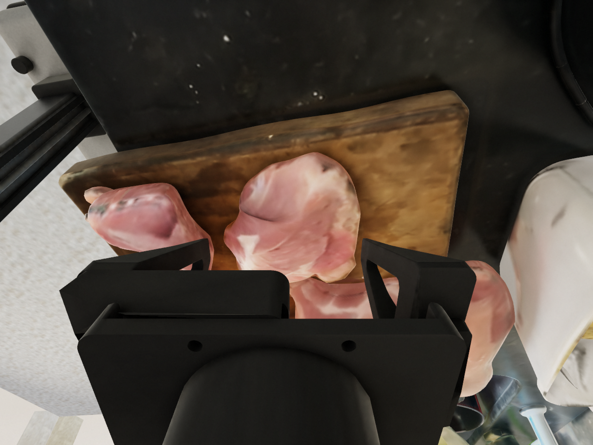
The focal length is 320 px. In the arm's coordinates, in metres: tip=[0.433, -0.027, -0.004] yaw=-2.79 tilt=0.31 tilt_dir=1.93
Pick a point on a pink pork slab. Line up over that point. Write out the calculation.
Pink pork slab: pixel (290, 199)
Where the gripper would land: (286, 210)
Gap right in the image ≈ 0.003 m
Gap up in the image ≈ 0.008 m
Image right, in the arm's axes = (cos(yaw), sin(yaw)) = (cos(-2.79), sin(-2.79)) = (-0.939, -0.344)
Image up, in the arm's axes = (-sin(yaw), cos(yaw)) = (0.344, -0.939)
Move = gap right * image right + gap up * image up = 0.003 * (-0.939, -0.344) + 0.008 * (0.344, -0.939) = (0.000, -0.009) m
New position = tip + move = (0.433, -0.027) + (0.000, -0.009) = (0.433, -0.036) m
Distance to move = sqrt(0.000^2 + (-0.009)^2) = 0.009 m
Lined up before the move (within 0.02 m)? 0.009 < 0.02, so yes
